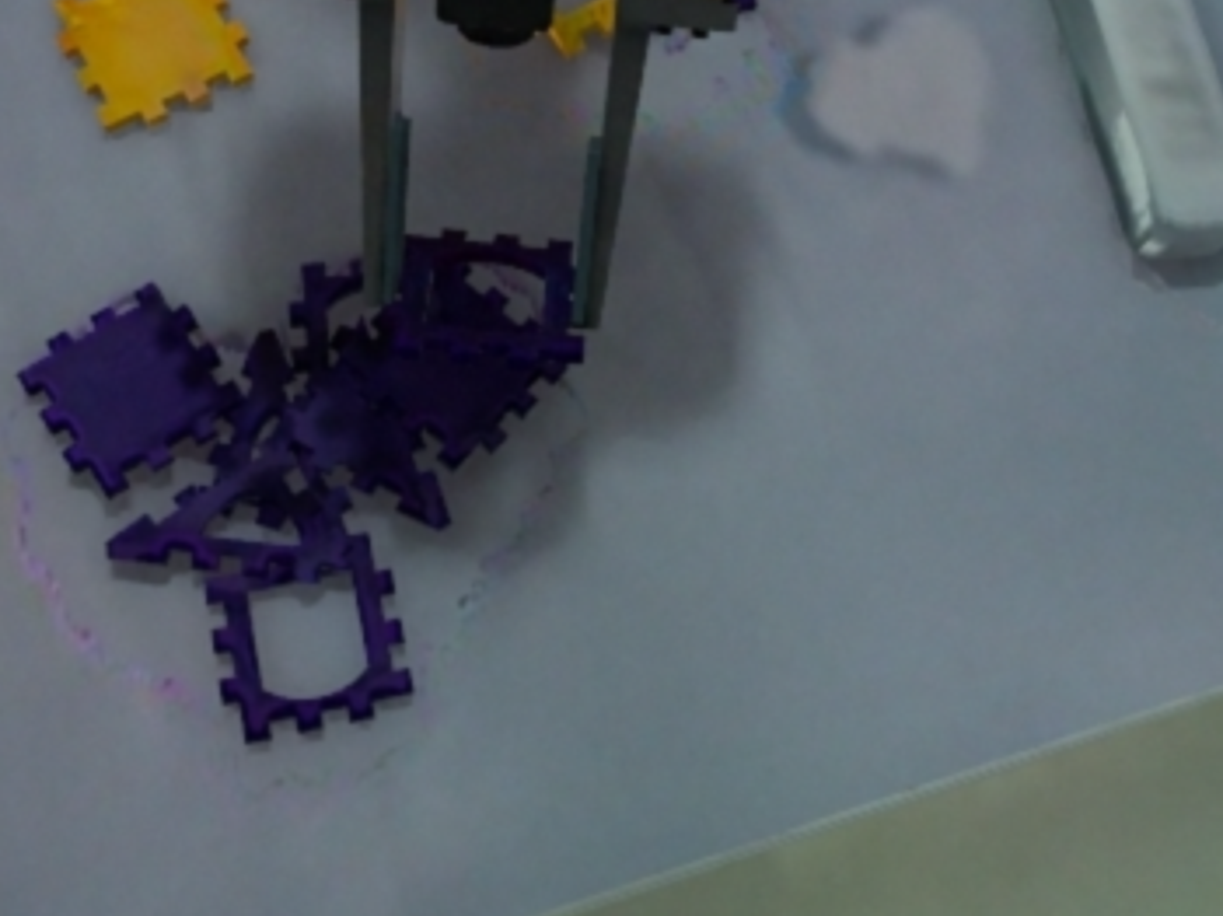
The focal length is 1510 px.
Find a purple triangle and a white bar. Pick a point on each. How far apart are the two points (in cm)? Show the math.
Purple triangle: at (351, 424), depth: about 42.2 cm
White bar: at (1126, 54), depth: about 44.8 cm
Gap in the image plane: about 25.2 cm
Depth gap = 44.8 - 42.2 = 2.6 cm
Total distance = sqrt(gap in the image plane^2 + depth gap^2) = sqrt(25.2^2 + 2.6^2) = 25.3 cm
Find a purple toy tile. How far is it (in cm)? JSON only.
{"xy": [267, 351], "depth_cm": 43.1}
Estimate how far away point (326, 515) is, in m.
0.419
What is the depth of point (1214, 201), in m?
0.437
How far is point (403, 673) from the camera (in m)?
0.409
